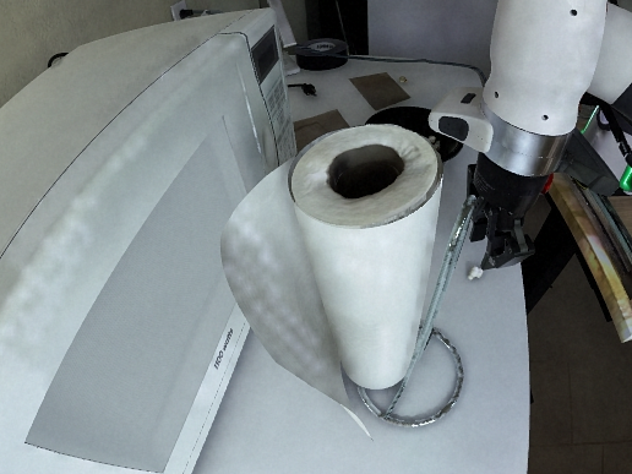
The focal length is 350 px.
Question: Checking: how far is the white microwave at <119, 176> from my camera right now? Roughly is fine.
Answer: 0.19 metres

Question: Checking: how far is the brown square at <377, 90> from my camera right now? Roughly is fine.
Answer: 0.80 metres

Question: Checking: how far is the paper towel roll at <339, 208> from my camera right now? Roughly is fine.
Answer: 0.17 metres

